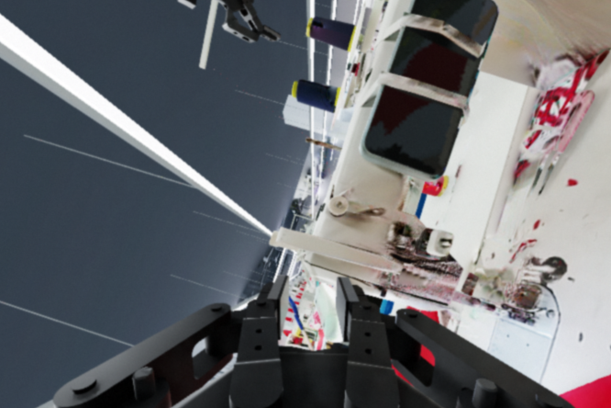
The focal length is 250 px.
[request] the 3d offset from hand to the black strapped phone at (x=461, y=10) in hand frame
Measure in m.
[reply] right by 0.119; up by 0.202; forward by 0.098
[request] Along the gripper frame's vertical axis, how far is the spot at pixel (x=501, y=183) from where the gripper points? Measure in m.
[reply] up by 0.068
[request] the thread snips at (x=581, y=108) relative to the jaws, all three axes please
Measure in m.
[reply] right by 0.255; up by 0.136; forward by 0.124
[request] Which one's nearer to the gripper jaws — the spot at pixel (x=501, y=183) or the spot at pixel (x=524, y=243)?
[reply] spot at pixel (x=524, y=243)
